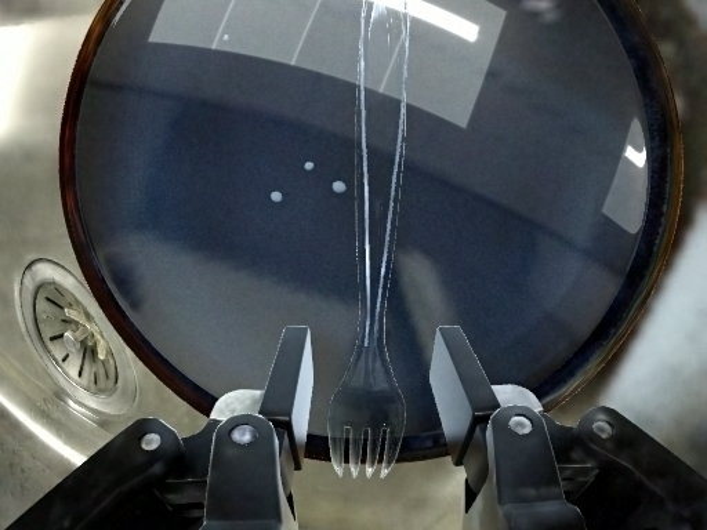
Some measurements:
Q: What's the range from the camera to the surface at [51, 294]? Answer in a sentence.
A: The depth of the surface at [51, 294] is 137 mm.
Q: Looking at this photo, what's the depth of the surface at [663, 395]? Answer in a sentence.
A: From the viewpoint of this photo, the surface at [663, 395] is 62 mm away.
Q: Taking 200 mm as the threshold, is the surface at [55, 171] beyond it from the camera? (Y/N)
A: N.
